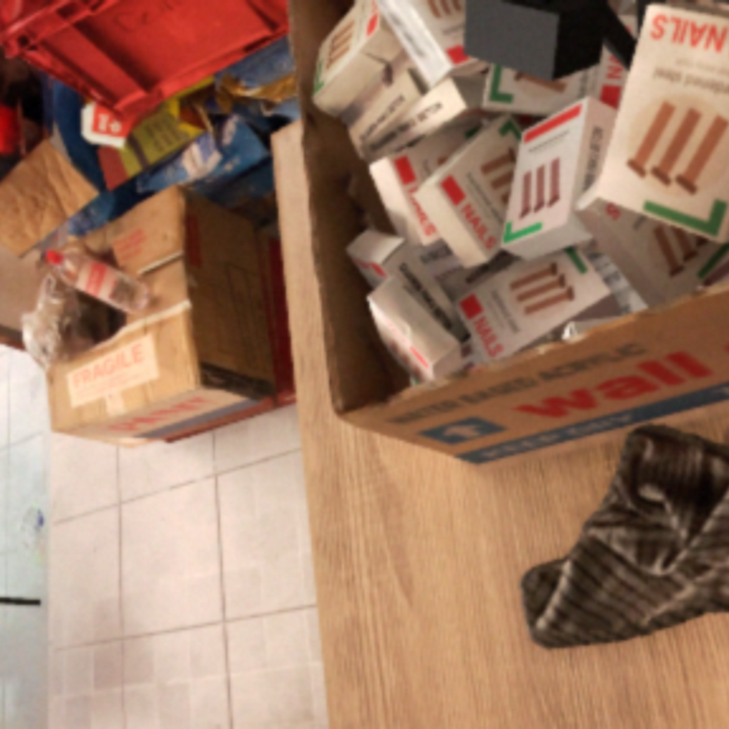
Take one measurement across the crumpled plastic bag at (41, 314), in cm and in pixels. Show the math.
Actual size ≈ 19.0 cm
Opposite edges: (39, 366), (44, 278)
Size in pixels = √((44 − 39)² + (366 − 278)²) = 88 px
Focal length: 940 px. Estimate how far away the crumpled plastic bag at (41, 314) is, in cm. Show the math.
Depth = focal length × actual size / size in pixels = 940 × 19.0 / 88 = 203.0 cm
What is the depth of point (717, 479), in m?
0.646
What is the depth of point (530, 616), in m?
0.706
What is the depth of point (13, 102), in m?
1.991
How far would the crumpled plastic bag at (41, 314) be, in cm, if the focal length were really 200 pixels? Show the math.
Depth = focal length × actual size / size in pixels = 200 × 19.0 / 88 = 43.2 cm
